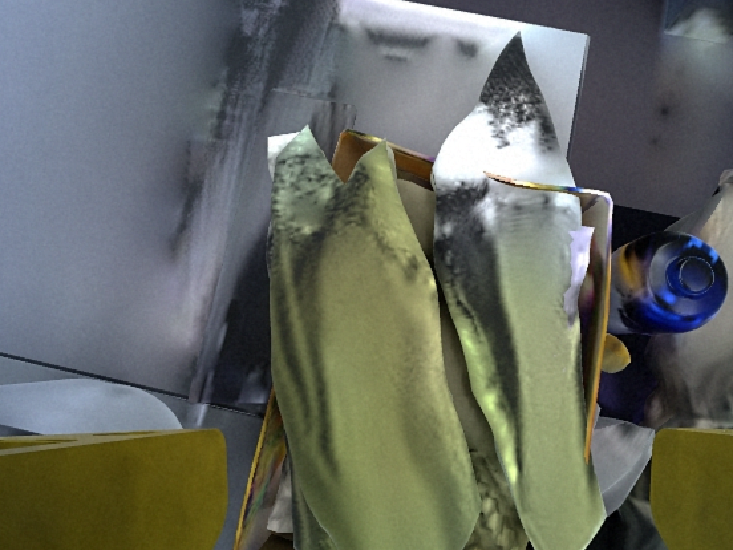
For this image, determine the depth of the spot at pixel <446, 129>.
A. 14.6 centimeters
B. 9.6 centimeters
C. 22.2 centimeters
C.
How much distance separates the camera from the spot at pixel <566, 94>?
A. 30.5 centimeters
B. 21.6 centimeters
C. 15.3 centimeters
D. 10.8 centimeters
B.
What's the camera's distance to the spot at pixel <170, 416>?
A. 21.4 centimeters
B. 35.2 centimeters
A.
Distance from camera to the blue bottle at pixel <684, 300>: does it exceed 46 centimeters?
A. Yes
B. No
B.
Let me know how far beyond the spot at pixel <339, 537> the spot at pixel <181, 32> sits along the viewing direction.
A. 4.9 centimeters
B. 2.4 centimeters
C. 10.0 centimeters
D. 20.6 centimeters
C.
